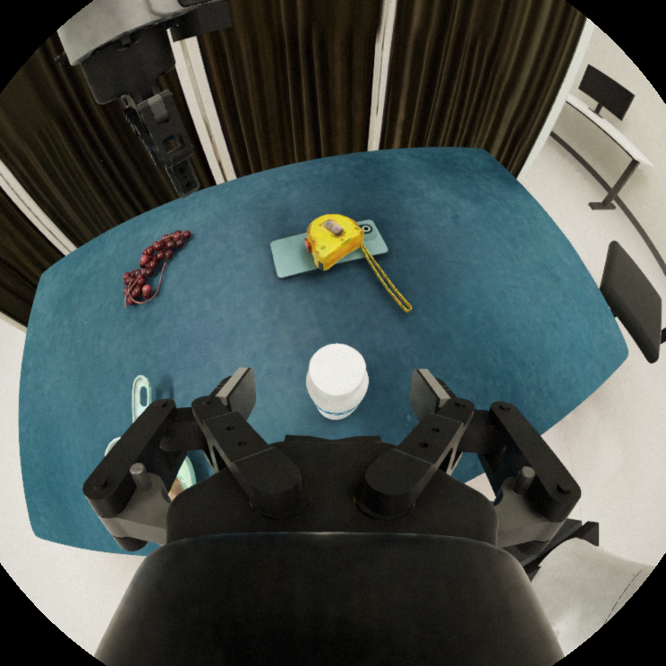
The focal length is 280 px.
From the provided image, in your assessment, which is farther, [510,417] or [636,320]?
[636,320]

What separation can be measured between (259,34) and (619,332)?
103.0cm

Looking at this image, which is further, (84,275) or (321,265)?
(84,275)

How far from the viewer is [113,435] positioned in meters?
0.286

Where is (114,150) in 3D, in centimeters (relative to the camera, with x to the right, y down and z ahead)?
(-60.0, -49.8, 47.7)

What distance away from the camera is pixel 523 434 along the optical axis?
0.076 metres

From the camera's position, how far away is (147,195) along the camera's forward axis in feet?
2.173

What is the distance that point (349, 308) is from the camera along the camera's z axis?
1.176 ft

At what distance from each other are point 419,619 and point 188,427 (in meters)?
0.103

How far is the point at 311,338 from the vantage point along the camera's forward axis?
1.123 feet

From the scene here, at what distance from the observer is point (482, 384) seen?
316 millimetres

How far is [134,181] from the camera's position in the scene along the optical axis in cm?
59.6

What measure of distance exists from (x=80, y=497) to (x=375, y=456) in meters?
0.477

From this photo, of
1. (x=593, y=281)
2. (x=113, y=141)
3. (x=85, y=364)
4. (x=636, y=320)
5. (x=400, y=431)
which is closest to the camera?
(x=400, y=431)

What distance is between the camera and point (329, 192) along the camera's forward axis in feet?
1.474

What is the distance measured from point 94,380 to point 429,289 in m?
0.524

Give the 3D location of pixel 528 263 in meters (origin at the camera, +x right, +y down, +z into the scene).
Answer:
(0.342, -0.119, 0.393)

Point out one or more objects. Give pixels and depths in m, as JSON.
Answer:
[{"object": "light green dustpan", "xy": [140, 383], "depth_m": 0.281}, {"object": "office chair", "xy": [616, 280], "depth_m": 0.682}, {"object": "smartphone", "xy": [286, 253], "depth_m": 0.384}, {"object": "yellow tape measure", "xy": [330, 236], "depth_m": 0.353}]
